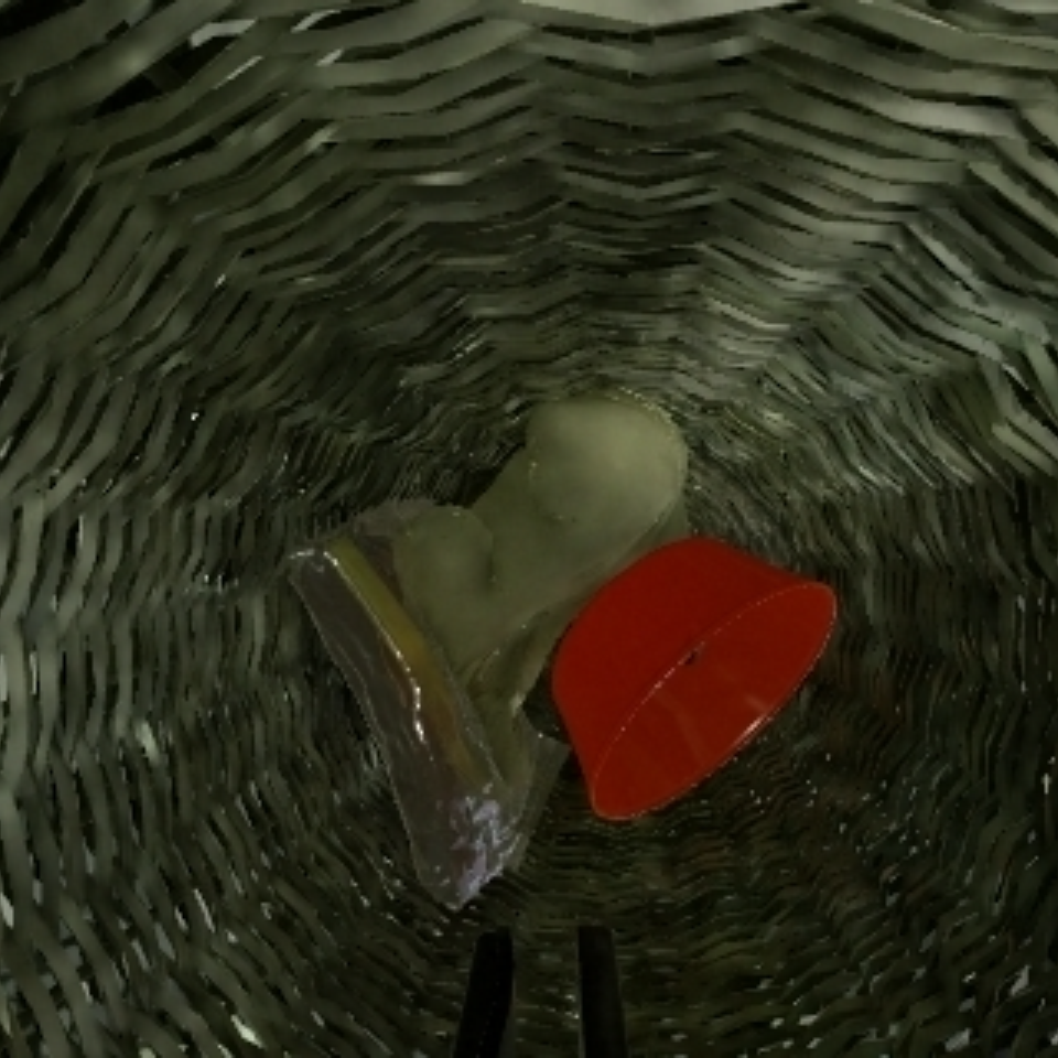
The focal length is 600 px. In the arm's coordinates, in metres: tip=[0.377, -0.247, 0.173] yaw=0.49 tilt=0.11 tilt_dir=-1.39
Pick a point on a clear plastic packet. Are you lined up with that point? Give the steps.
Clear plastic packet: pixel (441, 795)
Going straight down, the gripper lands at: (563, 694)
Gap right in the image ≈ -0.041 m
Gap up in the image ≈ -0.027 m
Image right, in the arm's axes = (cos(yaw), sin(yaw)) = (cos(0.49), sin(0.49)) = (0.882, 0.471)
Image up, in the arm's axes = (-sin(yaw), cos(yaw)) = (-0.471, 0.882)
Move = gap right × image right + gap up × image up = -0.041 × (0.882, 0.471) + (-0.027) × (-0.471, 0.882) = (-0.023, -0.043) m
Target = tip + move = (0.377, -0.247) + (-0.023, -0.043) = (0.354, -0.290) m
Length of the move = √((-0.023)² + (-0.043)²) = 0.049 m
Lined up (within 0.02 m)? 0.049 ≥ 0.02, so no
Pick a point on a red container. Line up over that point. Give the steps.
Red container: pixel (768, 646)
Going straight down, the gripper lands at: (563, 694)
Gap right in the image ≈ 0.090 m
Gap up in the image ≈ -0.001 m
Image right, in the arm's axes = (cos(yaw), sin(yaw)) = (cos(0.49), sin(0.49)) = (0.882, 0.471)
Image up, in the arm's axes = (-sin(yaw), cos(yaw)) = (-0.471, 0.882)
Move = gap right × image right + gap up × image up = 0.090 × (0.882, 0.471) + (-0.001) × (-0.471, 0.882) = (0.080, 0.042) m
Target = tip + move = (0.377, -0.247) + (0.080, 0.042) = (0.457, -0.205) m
Length of the move = √(0.080² + 0.042²) = 0.090 m
Lined up before the move (within 0.02 m)? 0.090 ≥ 0.02, so no
